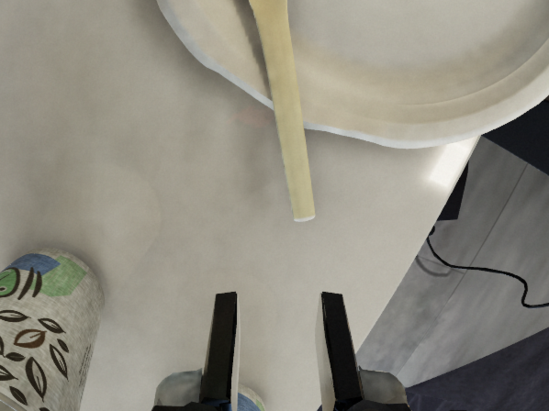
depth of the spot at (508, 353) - 1.40 metres
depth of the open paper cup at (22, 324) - 0.16 metres
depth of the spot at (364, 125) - 0.19 metres
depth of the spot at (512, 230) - 1.22 metres
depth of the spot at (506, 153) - 1.13 metres
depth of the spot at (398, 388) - 0.11 metres
